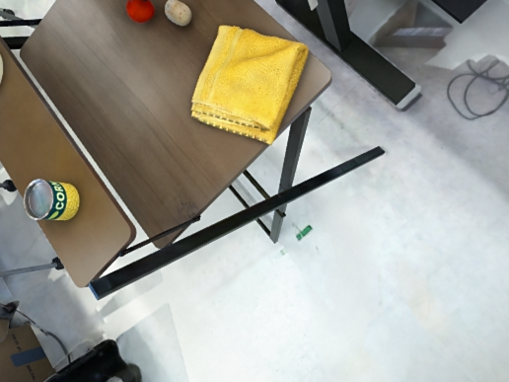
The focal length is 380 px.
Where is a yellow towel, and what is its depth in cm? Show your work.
Position in the image: (254, 97)
Opposite edges: (231, 132), (263, 35)
Apparent span = √((263 - 231)² + (132 - 35)²) = 102 px
Real span ≈ 17.3 cm
Distance = focal length × real span / apparent span = 380 × 17.3 / 102 = 64.5 cm
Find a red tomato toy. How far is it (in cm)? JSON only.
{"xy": [136, 7], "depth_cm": 73.9}
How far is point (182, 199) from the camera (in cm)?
72.3
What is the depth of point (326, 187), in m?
1.324
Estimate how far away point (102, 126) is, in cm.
81.0
